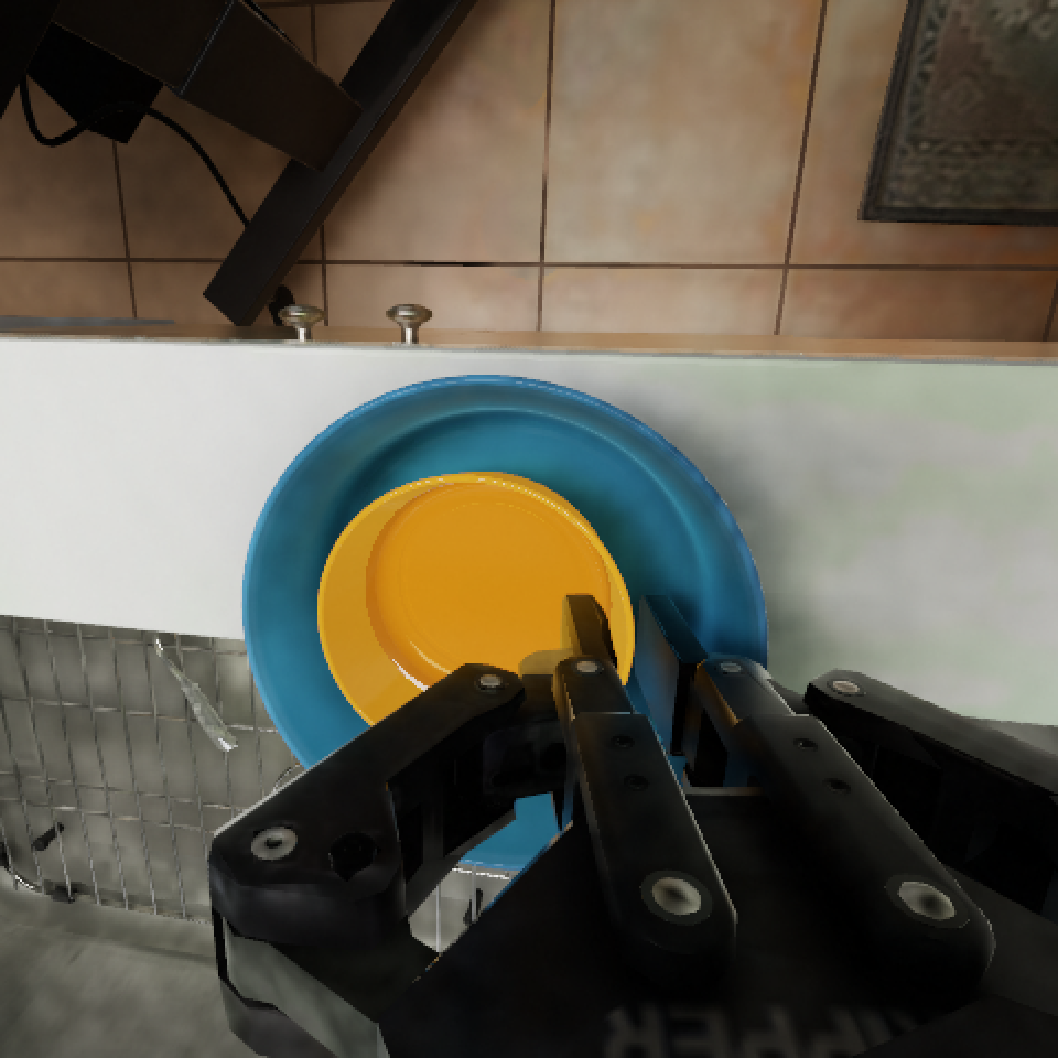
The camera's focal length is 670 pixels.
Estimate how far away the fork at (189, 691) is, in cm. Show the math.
Actual size ≈ 9.9 cm
Endpoints: (152, 639), (230, 749)
Apparent size = √((230 - 152)² + (749 - 639)²) = 135 px
Depth = focal length × actual size / apparent size = 670 × 9.9 / 135 = 49.1 cm
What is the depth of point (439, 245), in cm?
104.5
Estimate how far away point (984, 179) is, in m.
0.890
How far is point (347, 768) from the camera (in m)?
0.093
